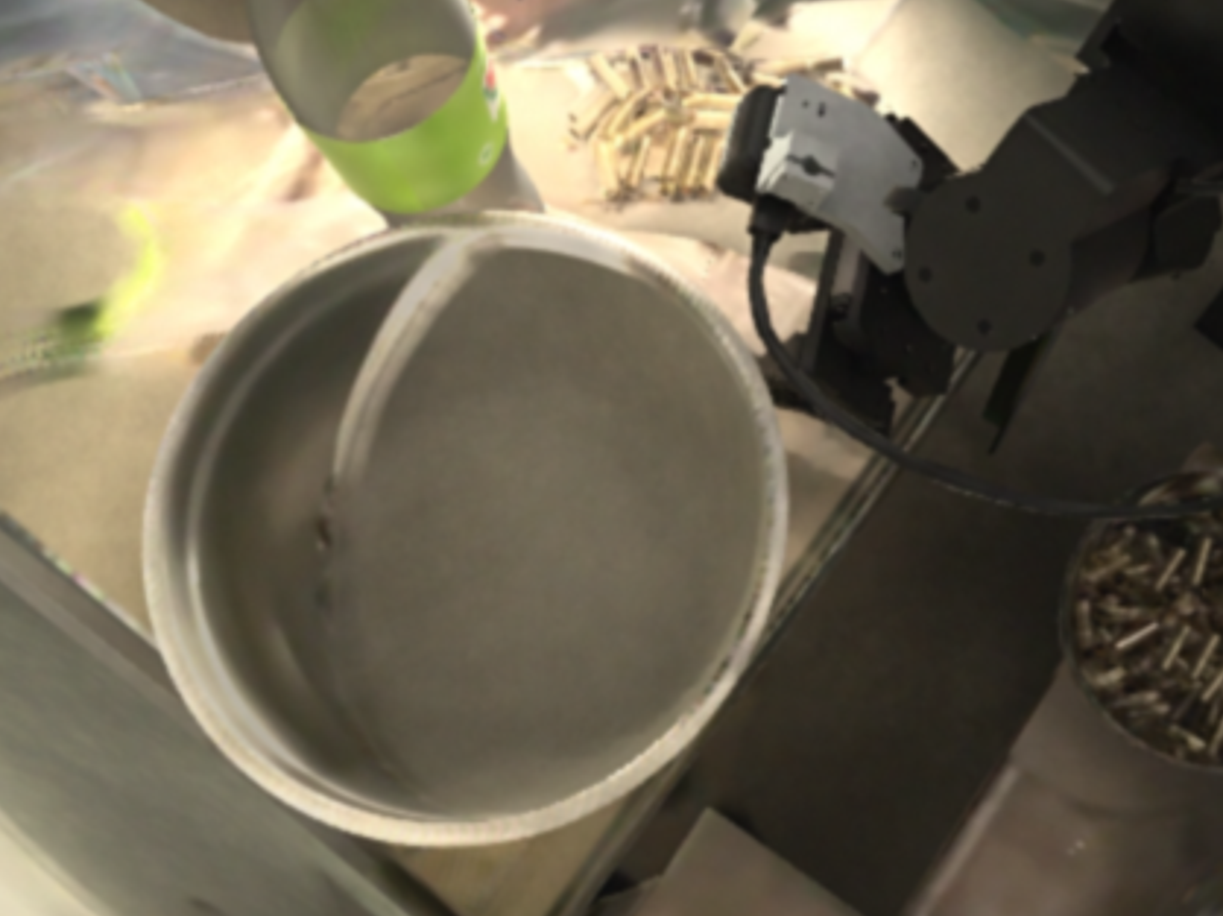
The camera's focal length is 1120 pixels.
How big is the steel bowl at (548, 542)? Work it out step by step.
True span ≈ 25.8 cm
Edge pixels: (143, 528), (786, 528)
Apparent span = 786 - 143 = 643 px
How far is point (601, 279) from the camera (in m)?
0.482
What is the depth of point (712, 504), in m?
0.523
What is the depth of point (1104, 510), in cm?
42.7
